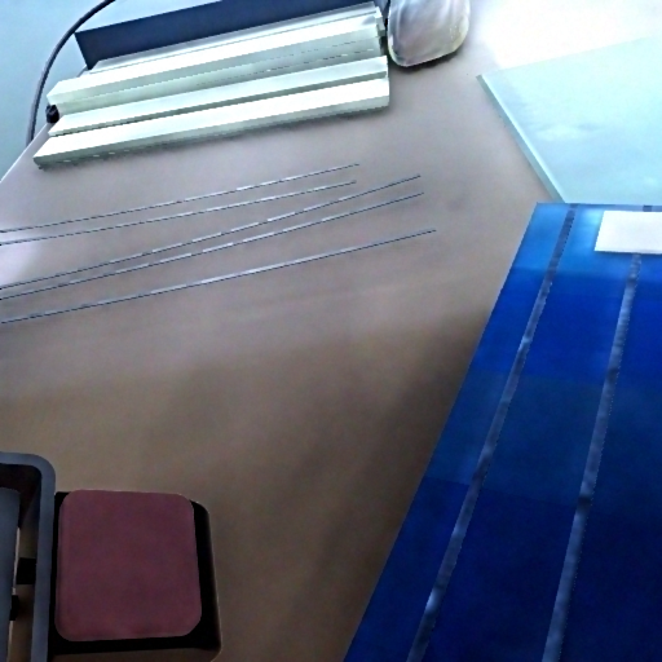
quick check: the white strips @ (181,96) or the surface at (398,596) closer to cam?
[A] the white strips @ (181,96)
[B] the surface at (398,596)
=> B
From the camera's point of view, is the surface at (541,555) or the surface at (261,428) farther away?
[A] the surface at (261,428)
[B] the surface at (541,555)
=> A
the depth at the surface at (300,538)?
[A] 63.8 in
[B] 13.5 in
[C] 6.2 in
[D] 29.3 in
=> C
